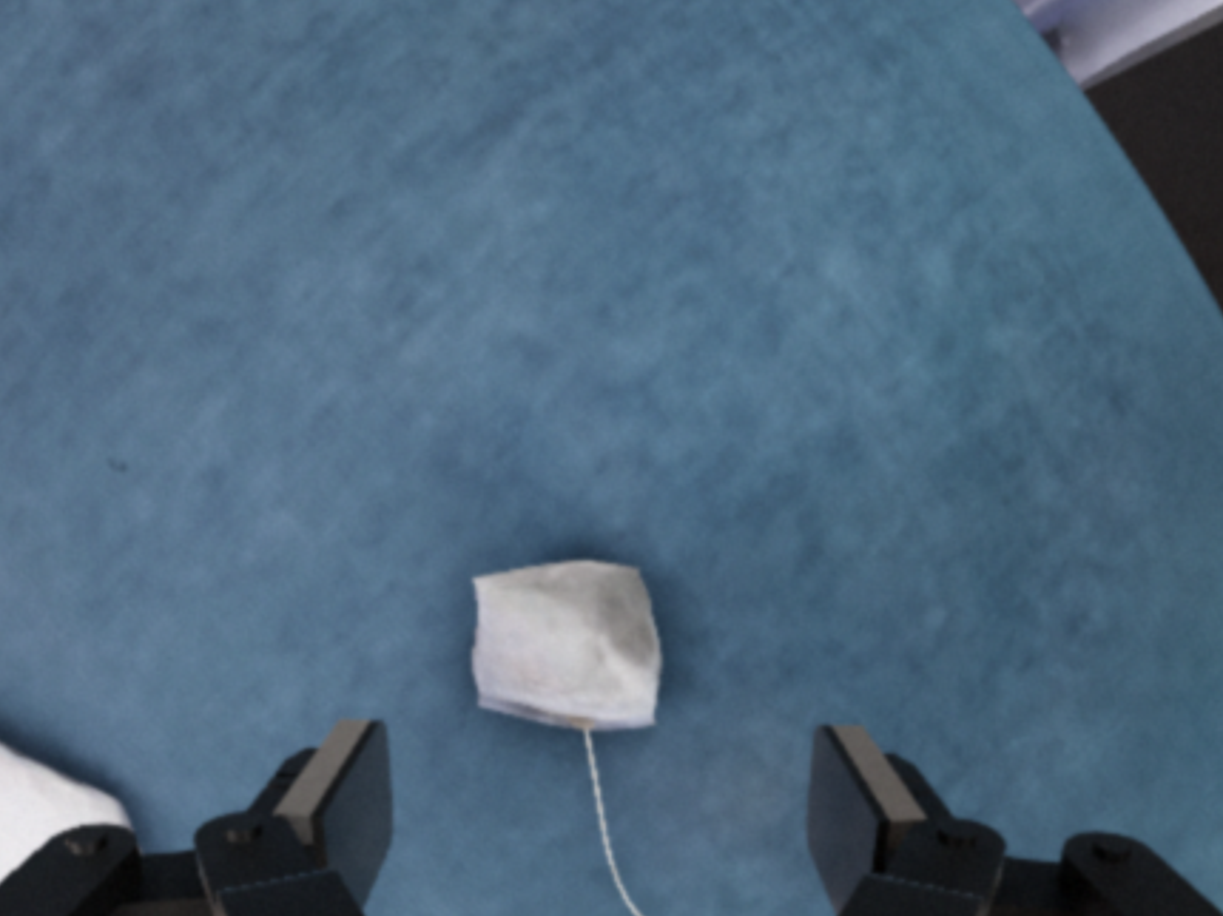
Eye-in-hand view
To fit around the tea bag near <558, 650>, the fingers should spread 1.8 inches.
The camera is separated from the tea bag near <558, 650> by 9.0 inches.
